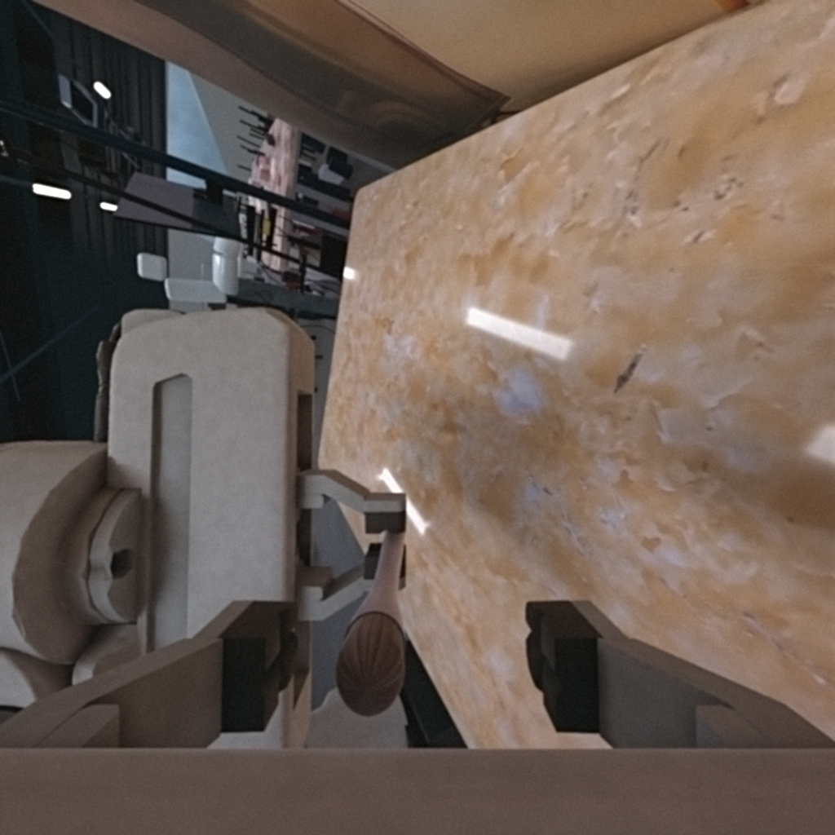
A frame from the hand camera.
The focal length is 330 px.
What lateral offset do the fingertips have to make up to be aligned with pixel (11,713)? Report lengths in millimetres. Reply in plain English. I need to move sideways to line up with pixel (11,713), and the move is 134 millimetres left.
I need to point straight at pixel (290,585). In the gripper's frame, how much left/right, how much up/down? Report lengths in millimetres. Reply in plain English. In the end effector's frame, pointing the fingers straight at pixel (290,585) calls for a shift of 50 millimetres left and 13 millimetres down.
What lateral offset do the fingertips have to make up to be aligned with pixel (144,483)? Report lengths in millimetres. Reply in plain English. I need to move sideways to line up with pixel (144,483), and the move is 107 millimetres left.
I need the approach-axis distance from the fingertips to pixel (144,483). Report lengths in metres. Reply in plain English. The forward distance from the fingertips along the gripper's pointing direction to pixel (144,483) is 0.046 metres.
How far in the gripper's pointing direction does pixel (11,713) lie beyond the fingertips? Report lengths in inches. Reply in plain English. Along the gripper's pointing direction, pixel (11,713) lies ahead of the fingertips by 1.2 inches.
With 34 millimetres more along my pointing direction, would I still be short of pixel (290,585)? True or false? true
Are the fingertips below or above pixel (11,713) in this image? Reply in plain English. In the image, the fingertips are above pixel (11,713).
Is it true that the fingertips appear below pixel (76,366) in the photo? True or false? True.
